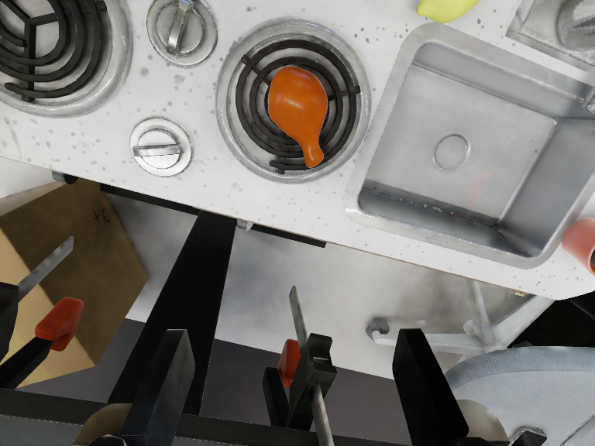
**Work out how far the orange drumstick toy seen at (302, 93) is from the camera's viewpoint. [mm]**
245 mm

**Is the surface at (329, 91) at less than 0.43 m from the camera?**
Yes

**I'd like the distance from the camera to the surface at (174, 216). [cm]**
90.4 cm

